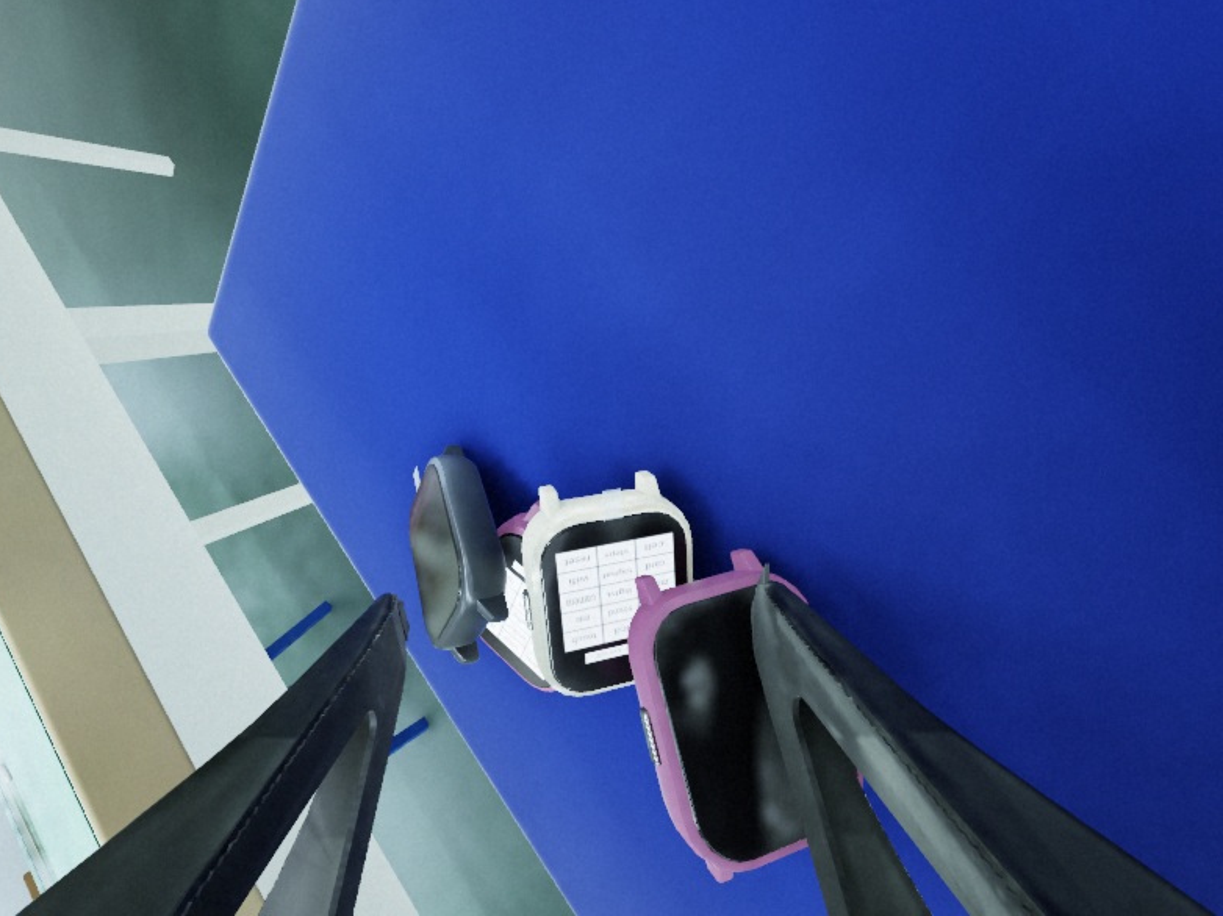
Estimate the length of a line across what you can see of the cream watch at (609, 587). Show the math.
Physical span ≈ 4.7 cm
Endpoints: (595, 495), (624, 686)
Span in pixels = sqrt((624 - 595)^2 + (686 - 495)^2) = 193 px
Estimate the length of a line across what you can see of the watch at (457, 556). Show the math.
Physical span ≈ 6.0 cm
Endpoints: (440, 455), (476, 660)
Span in pixels = sqrt((476 - 440)^2 + (660 - 455)^2) = 208 px
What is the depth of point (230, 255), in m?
0.216
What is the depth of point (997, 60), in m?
0.078
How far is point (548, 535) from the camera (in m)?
0.106
